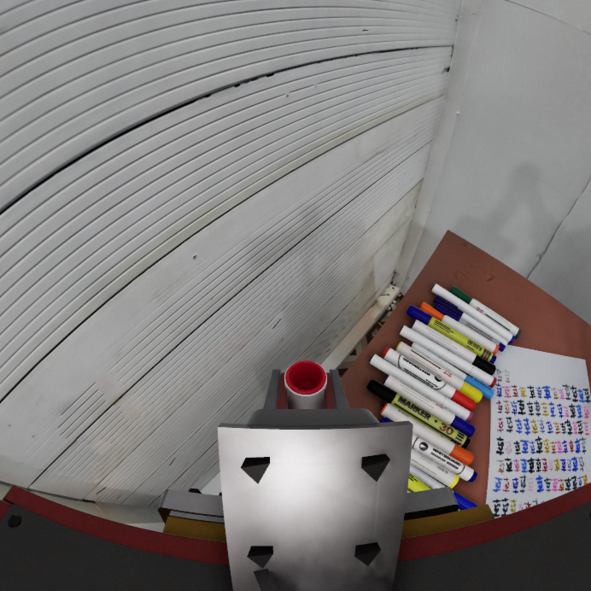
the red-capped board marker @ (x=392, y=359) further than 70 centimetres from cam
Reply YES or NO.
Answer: NO
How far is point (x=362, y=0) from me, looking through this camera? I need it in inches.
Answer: 12.2 inches
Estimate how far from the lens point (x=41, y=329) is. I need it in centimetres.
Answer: 24.5 centimetres
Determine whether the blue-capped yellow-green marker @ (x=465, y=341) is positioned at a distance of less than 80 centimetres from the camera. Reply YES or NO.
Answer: YES
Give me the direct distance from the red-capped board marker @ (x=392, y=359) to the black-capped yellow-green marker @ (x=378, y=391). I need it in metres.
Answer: 0.050 metres
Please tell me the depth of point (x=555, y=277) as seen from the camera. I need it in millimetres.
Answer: 817 millimetres
